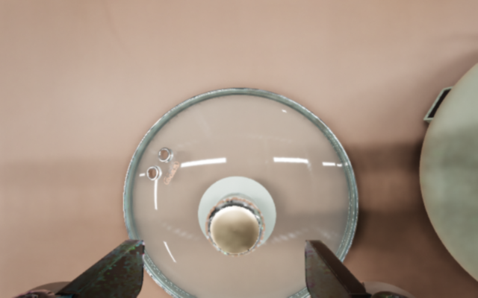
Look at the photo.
Prompt: the point at x=450, y=138 relative to the jaws, all three axes please
[centimeters] No need to be exact. Leave out the unit. Count right and down and forward as positive.
Response: [17, -6, 6]

Prompt: Is the point at x=26, y=46 to your left, gripper-wise? Yes or no?
Response: Yes

Prompt: Can you confirm the point at x=3, y=45 lies to the right of the end effector? Yes or no?
Response: No

Prompt: Q: Based on the wrist camera image, which vertical direction must the end effector shift to point directly at the point at x=26, y=46?
Response: up

Prompt: Is the point at x=3, y=45 beyond where the jaws end up after a 20 centimetres advance along their pointing direction? Yes or no?
Response: No

Prompt: What is the depth gap between the gripper fingertips and the point at x=26, y=46, along the approach direction only? [centimeters] No need to be exact. Leave out the unit.
Response: 11

